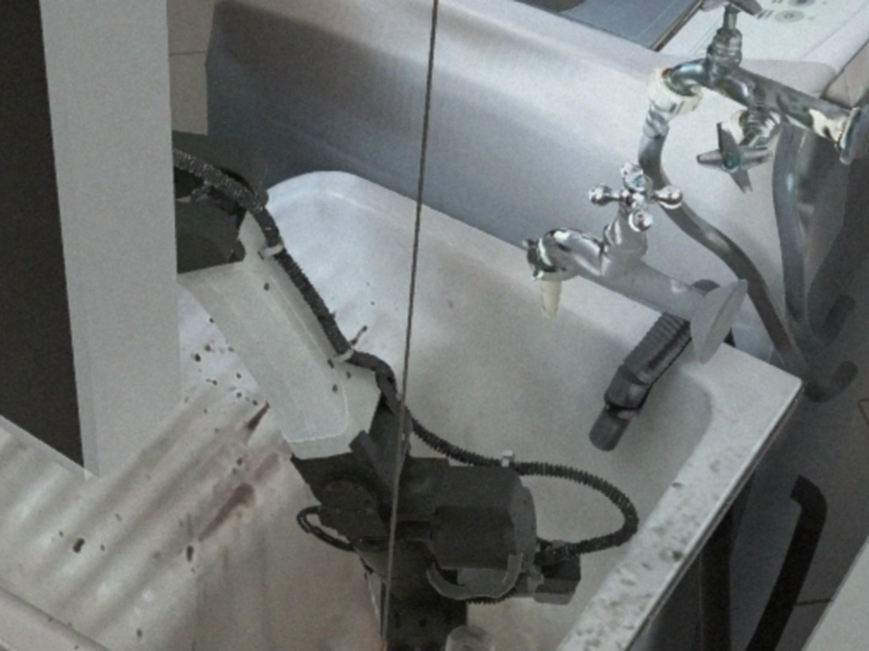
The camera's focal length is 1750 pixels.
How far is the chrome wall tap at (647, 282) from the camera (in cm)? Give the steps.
Real size ≈ 13.5 cm
Endpoints: (524, 246), (738, 310)
Size in pixels = √((738 − 524)² + (310 − 246)²) = 223 px
Depth = focal length × real size / size in pixels = 1750 × 13.5 / 223 = 105.9 cm
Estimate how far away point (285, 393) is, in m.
1.125
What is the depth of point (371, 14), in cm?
153.7
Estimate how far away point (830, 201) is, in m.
1.405
